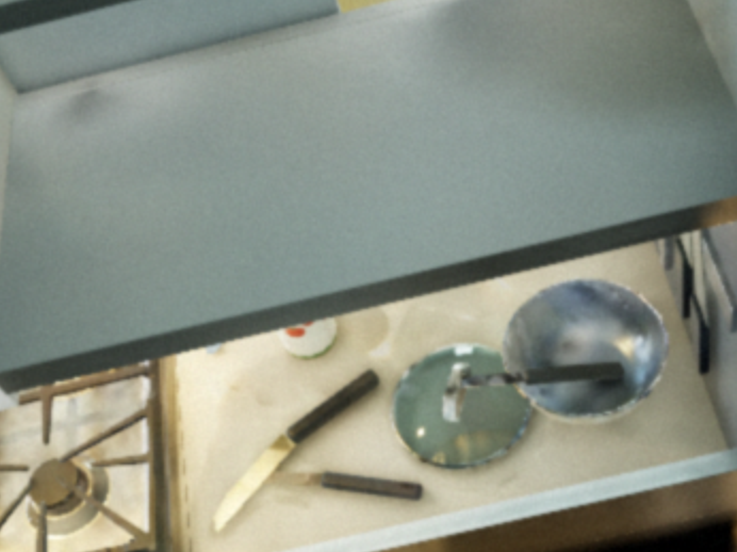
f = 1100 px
Is distance camera to the utensil near column 563, row 376 smaller than 2 feet? Return a boolean.
=> false
Depth estimate for the black handled knife near column 346, row 480, please.
=> ~4.3 feet
For pixel column 441, row 173 and pixel column 96, row 88, which is farther from the camera?
=> pixel column 96, row 88
depth of pixel column 3, row 444
=> ~5.0 feet
What's the distance from my viewpoint to pixel column 378, row 39?
=> ~3.1 feet
How much distance separates the camera from pixel column 280, row 99?
=> ~3.1 feet
What's the depth of pixel column 661, row 273 in this frame?
=> ~4.6 feet
